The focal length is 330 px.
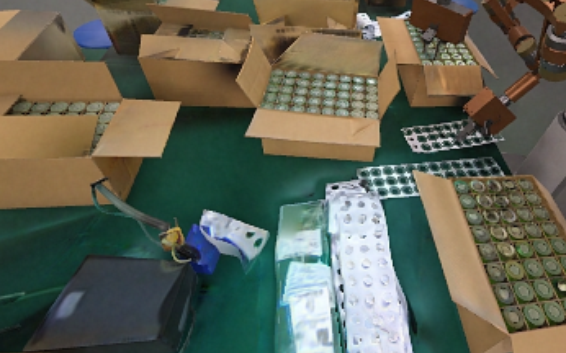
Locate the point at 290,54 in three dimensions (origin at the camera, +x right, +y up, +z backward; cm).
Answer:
(3.3, 33.0, -89.0)

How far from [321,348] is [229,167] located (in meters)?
0.49

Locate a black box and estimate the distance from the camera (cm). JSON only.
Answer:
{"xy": [120, 309], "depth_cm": 61.4}

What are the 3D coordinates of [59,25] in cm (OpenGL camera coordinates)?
(-62.6, 45.7, -113.9)

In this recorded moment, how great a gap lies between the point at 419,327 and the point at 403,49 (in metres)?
0.76

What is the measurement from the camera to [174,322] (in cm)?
61.9

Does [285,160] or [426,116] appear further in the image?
[426,116]

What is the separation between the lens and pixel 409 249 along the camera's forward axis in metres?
0.71

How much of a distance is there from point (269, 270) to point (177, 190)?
0.31 metres

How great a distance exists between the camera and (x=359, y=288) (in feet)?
2.17

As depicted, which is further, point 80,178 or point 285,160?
point 285,160

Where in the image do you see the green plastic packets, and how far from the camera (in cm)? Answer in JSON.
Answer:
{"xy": [301, 314], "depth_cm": 63.1}

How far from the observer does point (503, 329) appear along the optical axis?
45.4 cm

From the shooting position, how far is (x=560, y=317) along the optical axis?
0.45 metres

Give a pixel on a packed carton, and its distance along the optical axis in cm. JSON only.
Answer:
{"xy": [43, 167], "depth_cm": 77.2}

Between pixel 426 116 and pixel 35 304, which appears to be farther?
pixel 426 116

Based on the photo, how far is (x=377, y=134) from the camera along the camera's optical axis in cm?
71.8

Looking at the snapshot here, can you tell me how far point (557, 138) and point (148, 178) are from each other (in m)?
1.20

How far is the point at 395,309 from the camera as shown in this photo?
24.87 inches

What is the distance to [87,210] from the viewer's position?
2.838 feet
